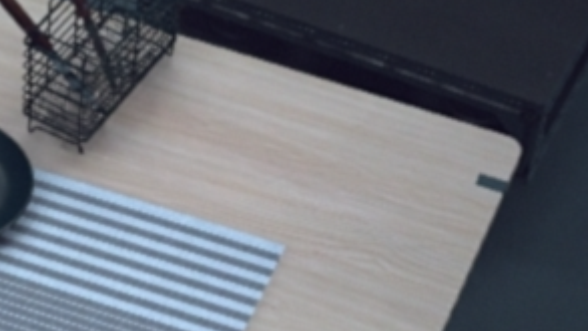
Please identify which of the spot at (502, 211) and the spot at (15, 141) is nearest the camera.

spot at (15, 141)

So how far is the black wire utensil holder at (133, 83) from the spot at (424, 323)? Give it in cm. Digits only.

42

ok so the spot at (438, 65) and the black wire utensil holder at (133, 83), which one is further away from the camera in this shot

spot at (438, 65)

